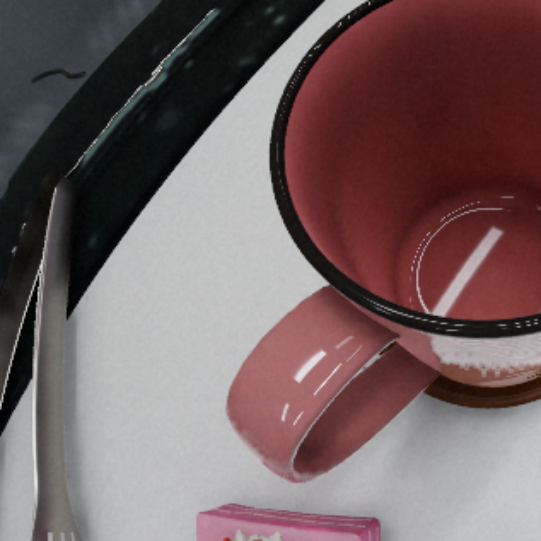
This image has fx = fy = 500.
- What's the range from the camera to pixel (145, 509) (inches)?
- approx. 9.0 inches
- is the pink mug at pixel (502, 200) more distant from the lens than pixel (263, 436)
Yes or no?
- yes
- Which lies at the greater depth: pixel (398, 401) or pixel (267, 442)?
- pixel (398, 401)
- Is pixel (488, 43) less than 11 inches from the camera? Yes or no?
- yes
